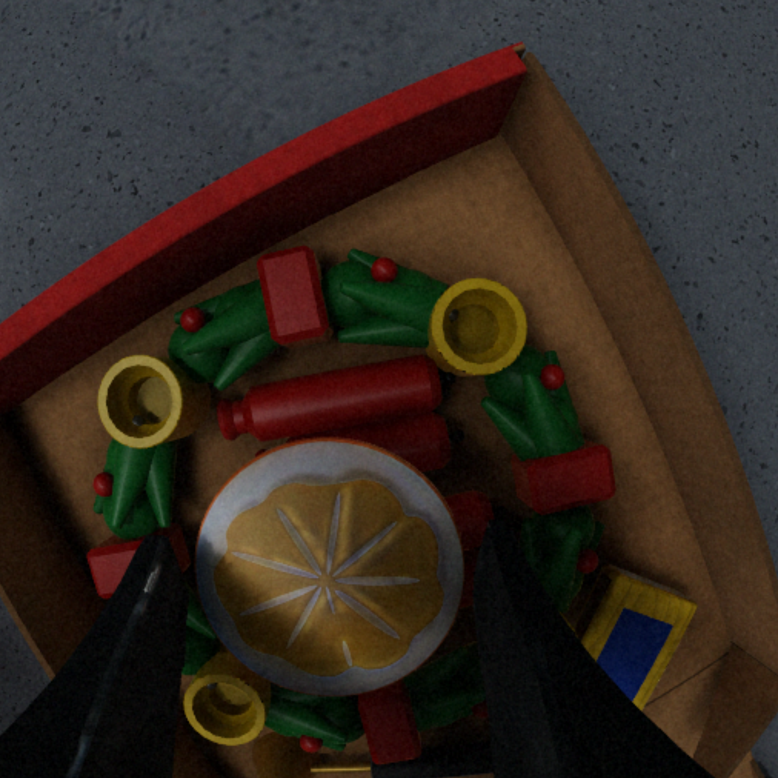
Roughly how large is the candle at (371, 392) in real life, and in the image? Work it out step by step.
Physical span ~ 6.5 cm
Endpoints: (218, 420), (454, 377)
Apparent span = sqrt((454 - 218)**2 + (420 - 377)**2) = 240 px
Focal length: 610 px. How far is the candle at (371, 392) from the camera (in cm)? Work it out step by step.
Distance = focal length * physical span / apparent span = 610 * 6.5 / 240 = 16.5 cm
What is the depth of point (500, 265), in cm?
17.0
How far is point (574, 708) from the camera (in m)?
0.076
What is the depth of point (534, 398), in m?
0.150
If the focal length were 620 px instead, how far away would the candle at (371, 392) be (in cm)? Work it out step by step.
Distance = focal length * physical span / apparent span = 620 * 6.5 / 240 = 16.8 cm
